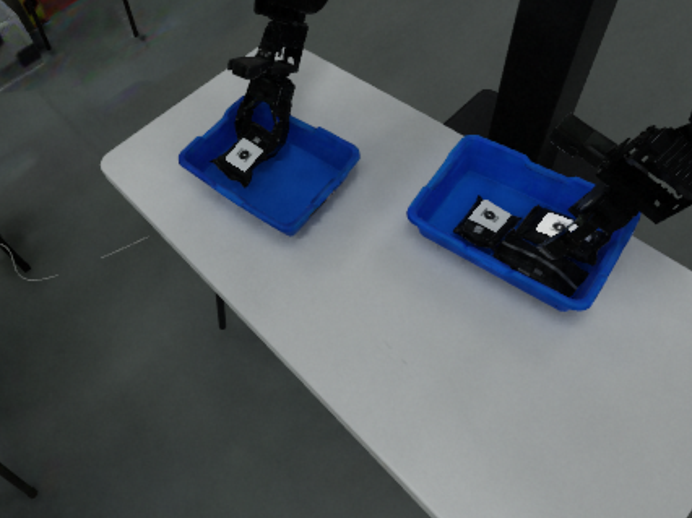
Q: Identify the one closer to the camera: the spot at pixel <163, 150> or the spot at pixel <299, 489>. Reply in plain English.
A: From the camera's viewpoint, the closer of the spot at pixel <163, 150> and the spot at pixel <299, 489> is the spot at pixel <163, 150>.
Q: Depth of the spot at pixel <621, 273> from the viewer? A rough figure will do. Reply in plain English.
A: From where the picture was taken, the spot at pixel <621, 273> is about 1.1 meters away.
Q: Given 0.69 meters, is the spot at pixel <531, 242> nearer the camera than that? (Y/N)
A: N.
